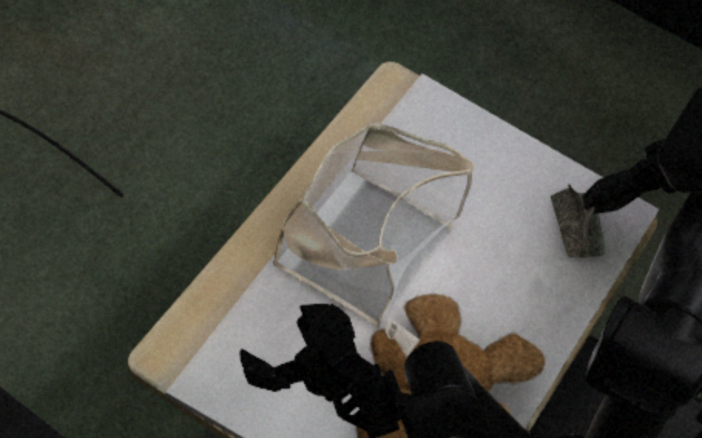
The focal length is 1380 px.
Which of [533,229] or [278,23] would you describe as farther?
[278,23]

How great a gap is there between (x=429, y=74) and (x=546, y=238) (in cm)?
105.2

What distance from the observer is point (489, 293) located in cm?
236.7

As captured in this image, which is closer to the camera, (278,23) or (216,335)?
(216,335)

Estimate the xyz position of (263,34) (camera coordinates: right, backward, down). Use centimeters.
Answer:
(-21.7, -340.8, -45.4)

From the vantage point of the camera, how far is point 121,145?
3181mm

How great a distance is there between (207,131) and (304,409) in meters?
1.172

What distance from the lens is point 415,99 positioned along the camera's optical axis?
2571mm

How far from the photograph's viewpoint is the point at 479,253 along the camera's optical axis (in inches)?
94.78

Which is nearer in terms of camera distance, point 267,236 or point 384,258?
point 384,258

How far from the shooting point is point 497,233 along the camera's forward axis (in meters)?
2.435

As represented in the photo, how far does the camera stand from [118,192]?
3.102m

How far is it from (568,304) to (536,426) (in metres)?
0.313

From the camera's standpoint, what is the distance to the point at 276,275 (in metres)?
2.334

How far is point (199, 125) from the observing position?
323.9cm

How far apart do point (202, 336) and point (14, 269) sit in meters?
0.855

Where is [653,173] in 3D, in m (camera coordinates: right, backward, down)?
(0.509, -2.317, -0.077)
